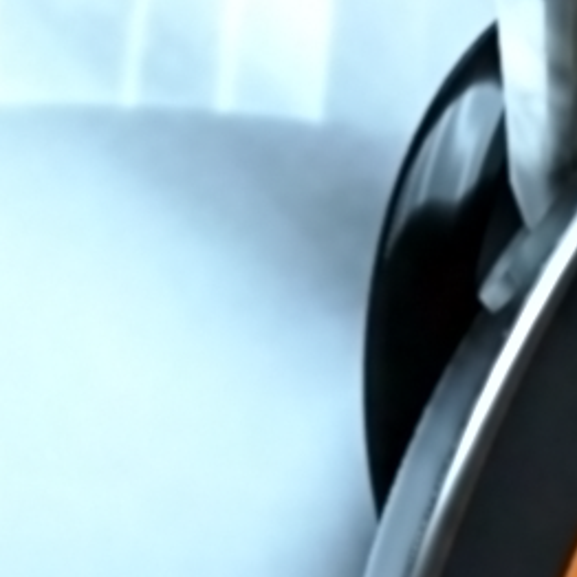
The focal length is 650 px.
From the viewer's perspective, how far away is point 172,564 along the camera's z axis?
0.091m

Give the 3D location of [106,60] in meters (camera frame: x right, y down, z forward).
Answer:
(-0.027, -0.034, 0.091)

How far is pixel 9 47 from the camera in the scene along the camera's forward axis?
0.287 ft

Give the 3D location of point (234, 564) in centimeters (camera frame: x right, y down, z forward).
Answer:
(-0.9, 4.2, 9.3)

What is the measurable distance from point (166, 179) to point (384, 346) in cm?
4.1

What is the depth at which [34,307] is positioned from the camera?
0.087m

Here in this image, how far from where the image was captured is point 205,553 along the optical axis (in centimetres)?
9.2

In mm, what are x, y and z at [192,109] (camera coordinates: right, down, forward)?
(-14, -27, 95)

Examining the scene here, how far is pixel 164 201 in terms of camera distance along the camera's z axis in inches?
3.66

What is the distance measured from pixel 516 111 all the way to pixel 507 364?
2.6 cm

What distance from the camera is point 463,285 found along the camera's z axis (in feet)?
0.329

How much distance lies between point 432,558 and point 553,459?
0.176 ft

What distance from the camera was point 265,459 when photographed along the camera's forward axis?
0.095 metres

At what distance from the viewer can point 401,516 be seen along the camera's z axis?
5.9cm

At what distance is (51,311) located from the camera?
0.088m
